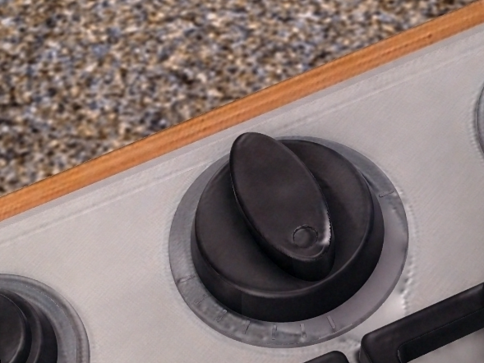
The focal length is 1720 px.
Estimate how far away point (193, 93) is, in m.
1.116
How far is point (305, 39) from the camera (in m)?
1.130
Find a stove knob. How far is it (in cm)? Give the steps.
Pixel: (289, 241)
Edges: (198, 202), (377, 261)
Size in the image = √((377 − 198)² + (261 − 202)²) = 188 px
Real size ≈ 4.6 cm
Depth = focal length × real size / size in the image = 1720 × 4.6 / 188 = 42.1 cm
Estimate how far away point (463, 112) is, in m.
0.441
